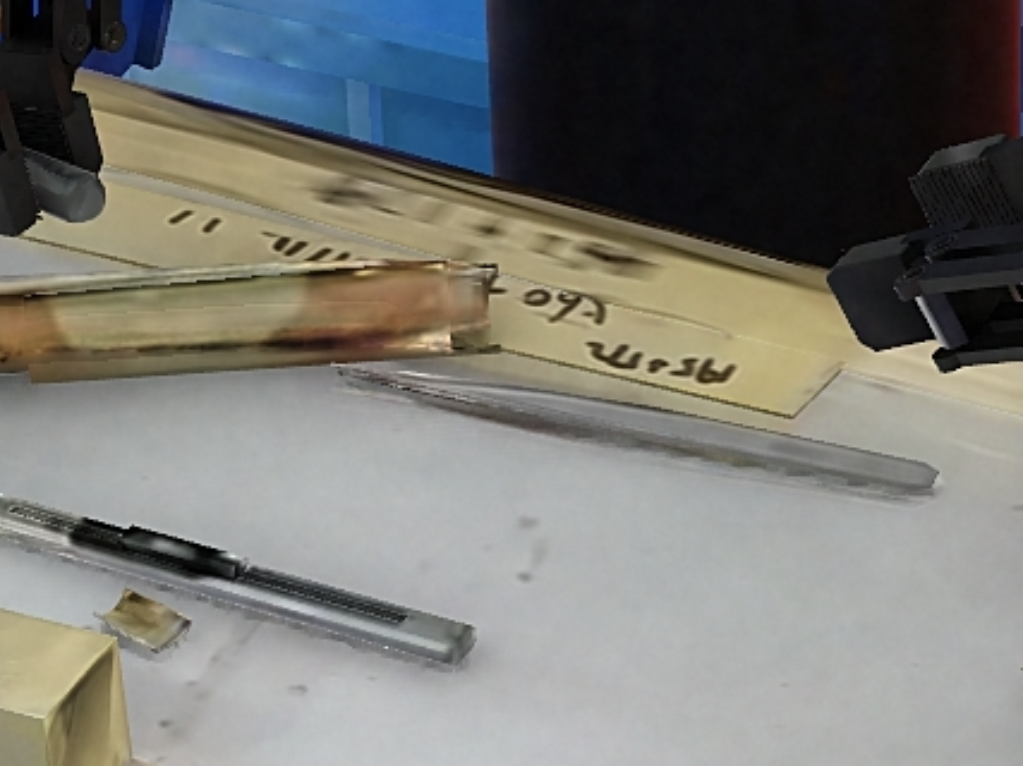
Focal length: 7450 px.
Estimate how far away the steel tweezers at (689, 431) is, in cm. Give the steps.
Physical size ≈ 12.3 cm
Opposite edges: (363, 366), (934, 480)
Size in the image = sqrt((934 - 363)^2 + (480 - 366)^2) = 582 px
Distance = focal length * physical size / size in the image = 7450 * 12.3 / 582 = 157.4 cm
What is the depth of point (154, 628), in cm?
147.6
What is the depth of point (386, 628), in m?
1.464
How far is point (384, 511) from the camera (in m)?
1.508
